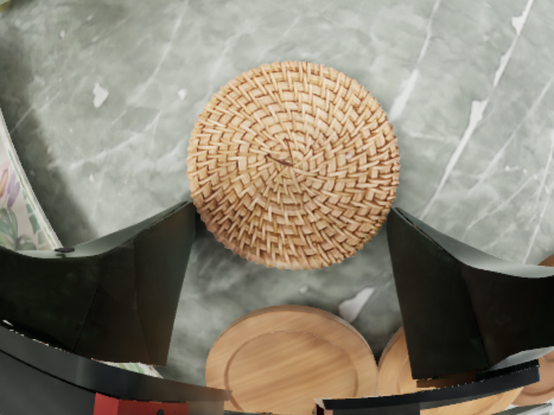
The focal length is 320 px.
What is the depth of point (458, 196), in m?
0.15
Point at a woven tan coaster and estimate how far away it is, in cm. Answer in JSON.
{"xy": [287, 190], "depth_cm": 14.5}
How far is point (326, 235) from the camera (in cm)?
14.5
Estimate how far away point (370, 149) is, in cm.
14.6
